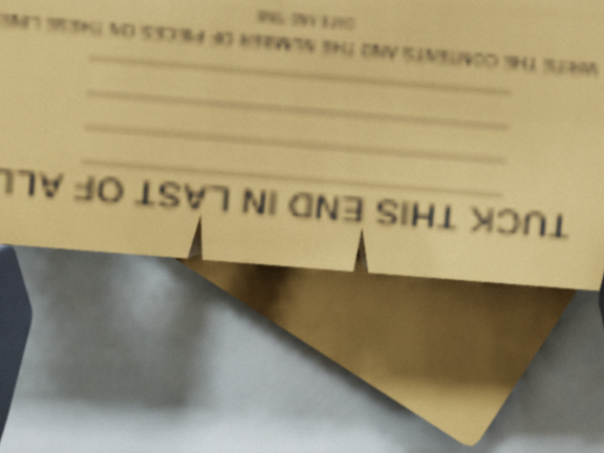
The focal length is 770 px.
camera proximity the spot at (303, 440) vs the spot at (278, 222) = The spot at (278, 222)
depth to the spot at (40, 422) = 0.218 m
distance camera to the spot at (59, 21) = 0.154 m
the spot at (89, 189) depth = 0.154 m
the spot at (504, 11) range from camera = 0.151 m
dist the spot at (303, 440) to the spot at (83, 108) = 0.112 m
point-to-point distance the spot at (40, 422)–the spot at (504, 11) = 0.163 m
